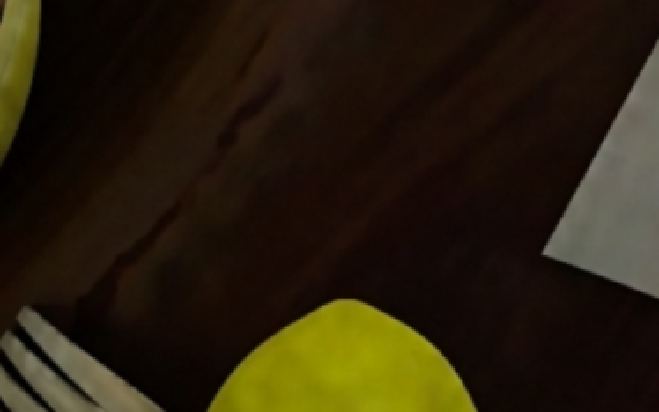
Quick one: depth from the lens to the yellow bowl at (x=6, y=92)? approx. 20.5 centimetres
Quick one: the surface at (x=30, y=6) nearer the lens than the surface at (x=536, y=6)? yep
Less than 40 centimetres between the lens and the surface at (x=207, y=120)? yep
